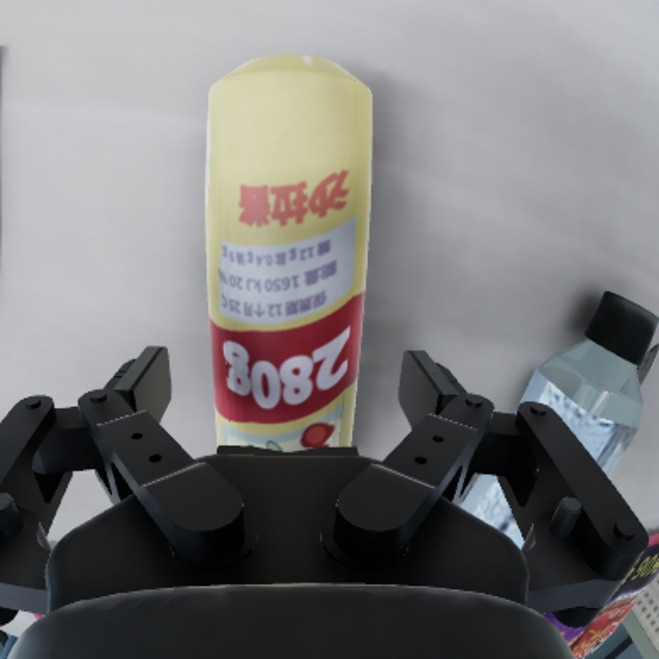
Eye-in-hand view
| more distant of the point at 282,615 / the yellow squeeze bottle near 268,180 | the yellow squeeze bottle near 268,180 |
| true distance the point at 302,346 to the yellow squeeze bottle near 268,180 | 5.1 cm |
| lens-to-point at 578,553 distance | 6.4 cm |
| depth of the point at 302,346 | 12.9 cm |
| depth to the point at 363,375 | 19.9 cm |
| the point at 82,112 to the point at 232,9 dist | 8.0 cm |
